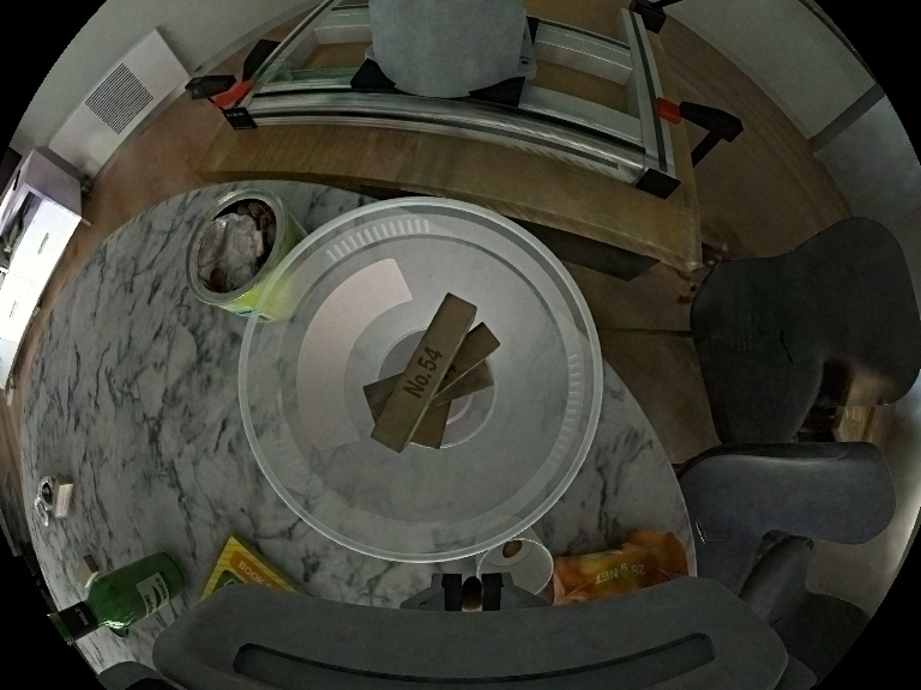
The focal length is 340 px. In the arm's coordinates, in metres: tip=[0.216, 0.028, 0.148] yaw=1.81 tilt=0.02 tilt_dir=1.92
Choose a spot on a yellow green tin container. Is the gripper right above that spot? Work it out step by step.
Yellow green tin container: pixel (206, 252)
Spot straight below the gripper: (466, 532)
Gap right in the picture: about -0.186 m
Gap up in the picture: about 0.194 m
Picture right, in the arm's axes = (cos(yaw), sin(yaw)) = (cos(1.81), sin(1.81)) = (-0.237, 0.972)
Picture up, in the arm's axes = (-sin(yaw), cos(yaw)) = (-0.972, -0.237)
Move = gap right * picture right + gap up * picture up = -0.186 * (-0.237, 0.972) + 0.194 * (-0.972, -0.237) = (-0.144, -0.227) m
New position = tip + move = (0.216, 0.028) + (-0.144, -0.227) = (0.072, -0.199) m
Distance to move = sqrt((-0.144)^2 + (-0.227)^2) = 0.269 m
Lined up (within 0.02 m)? 0.269 >= 0.02, so no
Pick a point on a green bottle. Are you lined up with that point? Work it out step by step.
Green bottle: pixel (160, 582)
Spot straight below the gripper: (466, 532)
Gap right in the picture: about -0.271 m
Gap up in the picture: about -0.085 m
Picture right, in the arm's axes = (cos(yaw), sin(yaw)) = (cos(1.81), sin(1.81)) = (-0.237, 0.972)
Picture up, in the arm's axes = (-sin(yaw), cos(yaw)) = (-0.972, -0.237)
Move = gap right * picture right + gap up * picture up = -0.271 * (-0.237, 0.972) + (-0.085) * (-0.972, -0.237) = (0.147, -0.243) m
New position = tip + move = (0.216, 0.028) + (0.147, -0.243) = (0.363, -0.215) m
Distance to move = sqrt(0.147^2 + (-0.243)^2) = 0.284 m
Lined up (within 0.02 m)? 0.284 >= 0.02, so no
